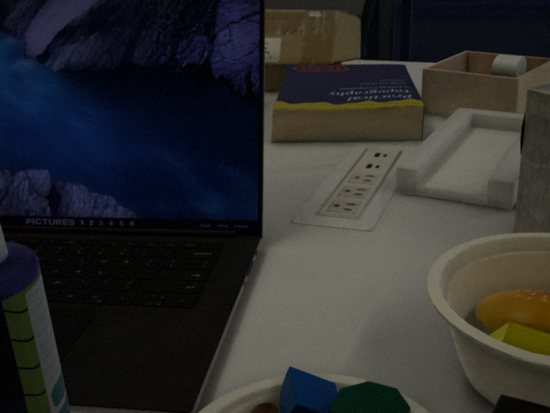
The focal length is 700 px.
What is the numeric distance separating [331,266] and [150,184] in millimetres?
177

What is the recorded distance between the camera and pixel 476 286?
46.1 centimetres

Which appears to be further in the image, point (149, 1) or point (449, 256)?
point (149, 1)

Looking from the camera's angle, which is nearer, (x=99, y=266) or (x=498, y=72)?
(x=99, y=266)

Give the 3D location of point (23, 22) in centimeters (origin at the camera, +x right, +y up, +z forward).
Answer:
(-22.7, 16.5, 63.1)

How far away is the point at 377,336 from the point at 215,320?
111 mm

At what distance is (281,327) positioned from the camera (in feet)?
1.612

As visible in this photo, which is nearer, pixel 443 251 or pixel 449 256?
pixel 449 256

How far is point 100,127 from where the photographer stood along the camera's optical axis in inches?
24.51

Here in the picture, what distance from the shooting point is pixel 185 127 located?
610 millimetres

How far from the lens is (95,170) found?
62.5cm

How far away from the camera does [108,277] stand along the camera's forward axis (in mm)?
545

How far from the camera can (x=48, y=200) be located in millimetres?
633

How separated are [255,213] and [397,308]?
15.7 cm

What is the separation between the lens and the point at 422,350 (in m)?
0.458

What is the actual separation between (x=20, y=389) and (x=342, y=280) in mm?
298

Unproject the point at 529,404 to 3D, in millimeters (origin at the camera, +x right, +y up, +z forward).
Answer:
(45, -35, 123)

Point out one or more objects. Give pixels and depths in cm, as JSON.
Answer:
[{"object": "white tray", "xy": [483, 170], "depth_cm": 72.1}, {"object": "blue textbook", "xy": [400, 112], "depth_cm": 83.6}]
